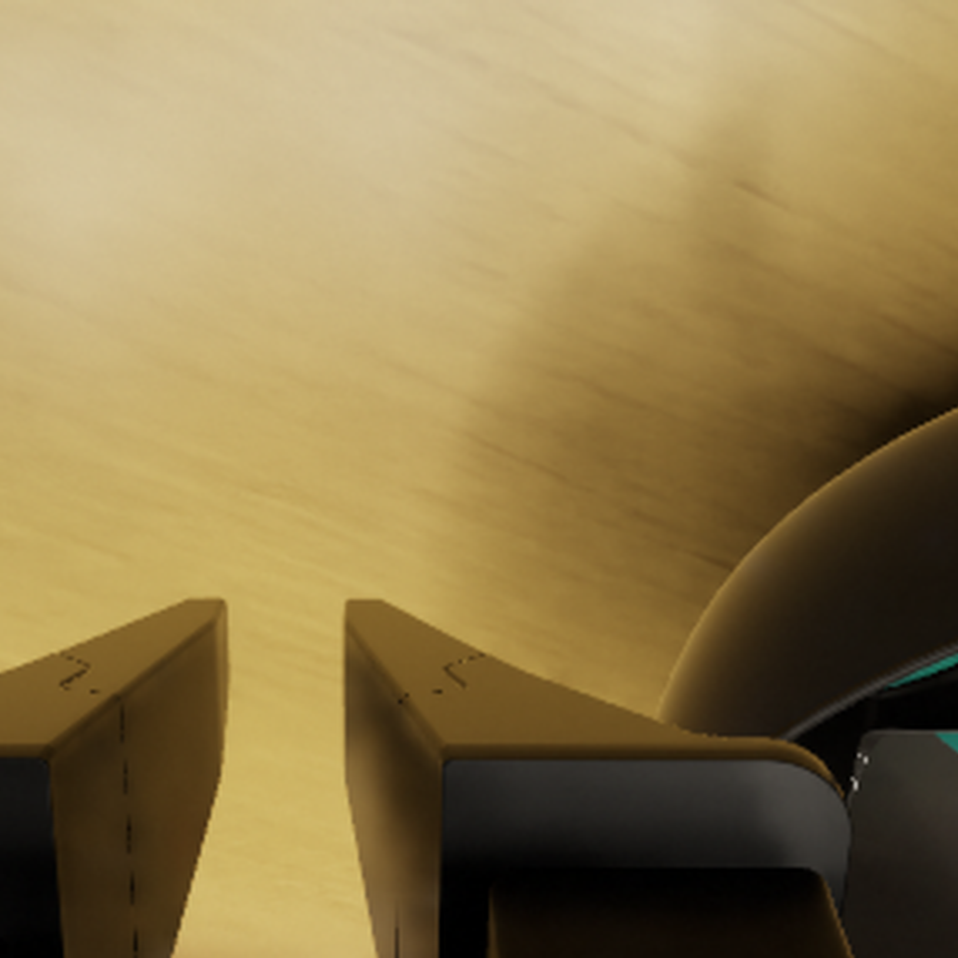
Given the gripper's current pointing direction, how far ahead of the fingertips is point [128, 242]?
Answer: It's 3.4 inches.
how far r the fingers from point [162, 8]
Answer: Distance is 3.5 inches.
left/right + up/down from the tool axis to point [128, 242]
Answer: 1.0 inches to the left and 0.6 inches up.
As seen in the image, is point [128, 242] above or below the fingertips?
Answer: Point [128, 242] appears above the fingertips in the image.
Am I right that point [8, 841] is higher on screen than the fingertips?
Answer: No.
